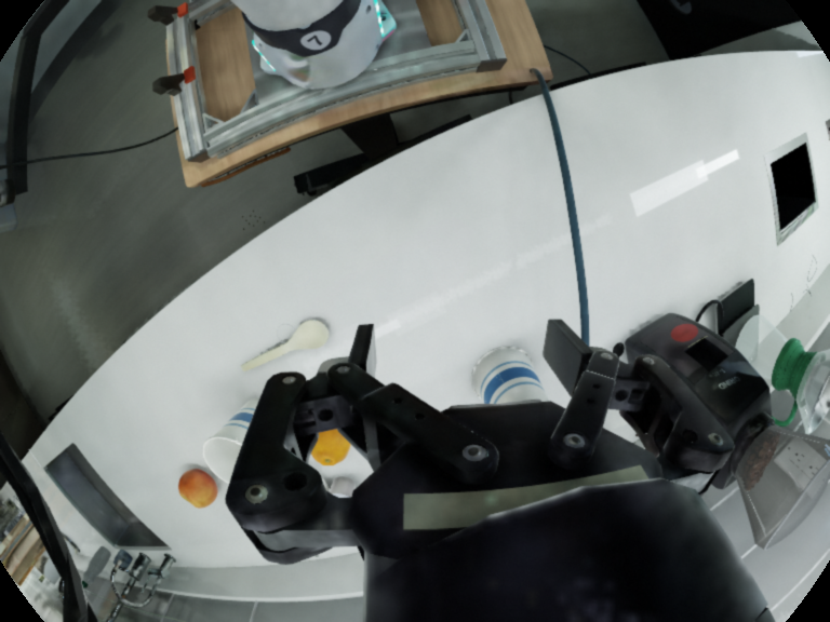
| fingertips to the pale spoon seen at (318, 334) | 137 mm left; 108 mm down; 214 mm forward. |
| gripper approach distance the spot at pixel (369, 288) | 221 mm. |
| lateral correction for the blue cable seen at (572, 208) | 128 mm right. |
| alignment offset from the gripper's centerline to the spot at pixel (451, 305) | 28 mm right; 73 mm down. |
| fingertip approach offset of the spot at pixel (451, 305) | 218 mm. |
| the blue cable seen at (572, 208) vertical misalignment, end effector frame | 56 mm up. |
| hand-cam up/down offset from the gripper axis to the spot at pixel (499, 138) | 127 mm up. |
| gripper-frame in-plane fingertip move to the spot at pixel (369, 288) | 70 mm left; 52 mm down. |
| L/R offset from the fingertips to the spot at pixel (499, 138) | 82 mm right. |
